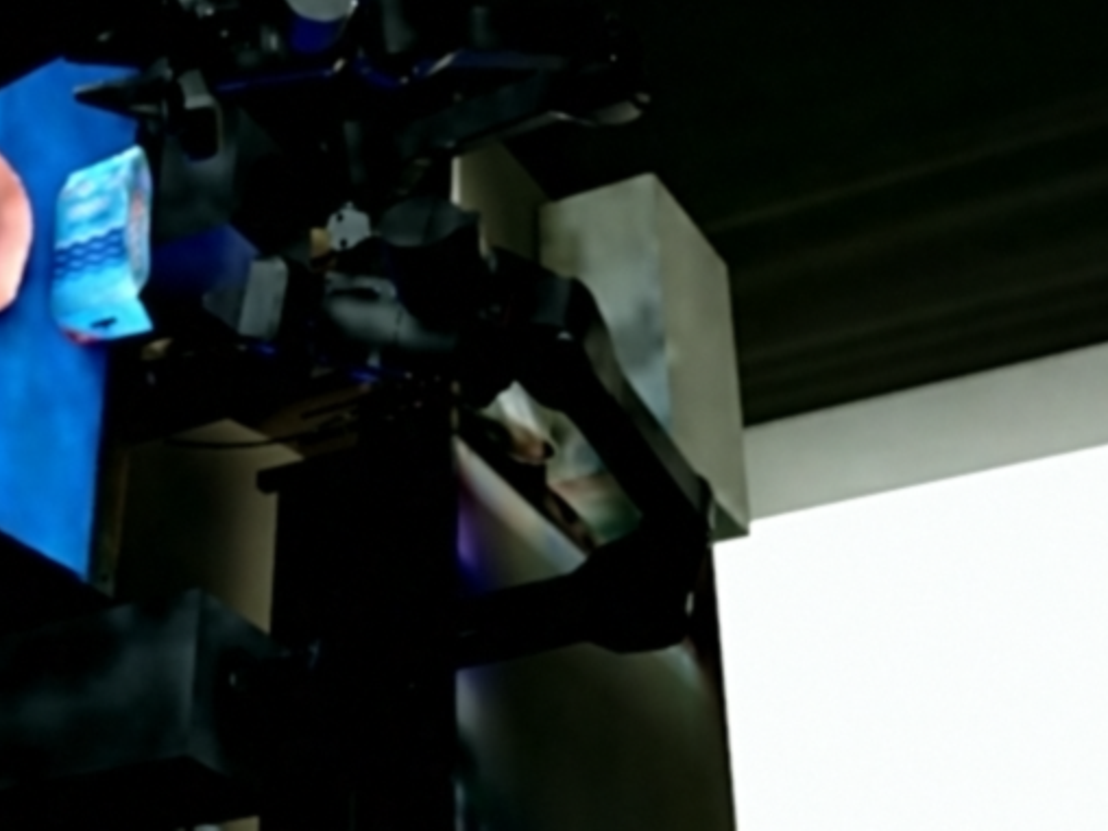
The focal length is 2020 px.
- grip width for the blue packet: 0.08 m
